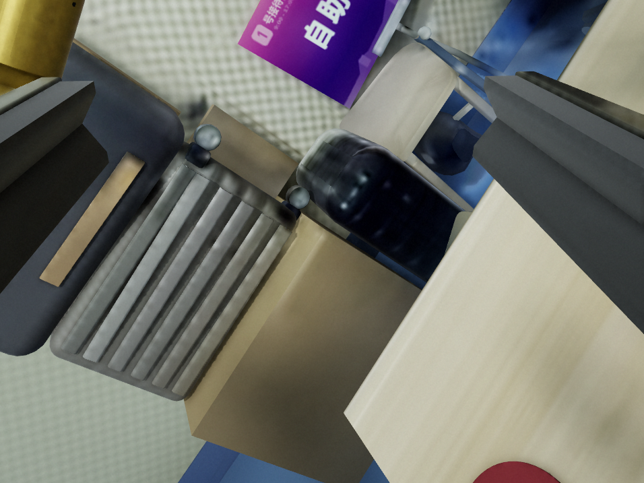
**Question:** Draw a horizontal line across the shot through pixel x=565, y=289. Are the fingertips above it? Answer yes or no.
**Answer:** Yes

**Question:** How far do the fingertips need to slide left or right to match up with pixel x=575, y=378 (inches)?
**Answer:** Right by 8 inches

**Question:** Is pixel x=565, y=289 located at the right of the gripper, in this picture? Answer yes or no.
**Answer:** Yes

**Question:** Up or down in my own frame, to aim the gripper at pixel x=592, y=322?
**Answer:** Down

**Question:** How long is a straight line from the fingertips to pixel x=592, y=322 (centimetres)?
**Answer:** About 33 centimetres

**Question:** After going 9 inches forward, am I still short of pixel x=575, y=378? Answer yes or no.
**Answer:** No

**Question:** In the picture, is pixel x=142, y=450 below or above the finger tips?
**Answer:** Below

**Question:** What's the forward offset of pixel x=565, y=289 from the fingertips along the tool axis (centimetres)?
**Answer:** About 17 centimetres

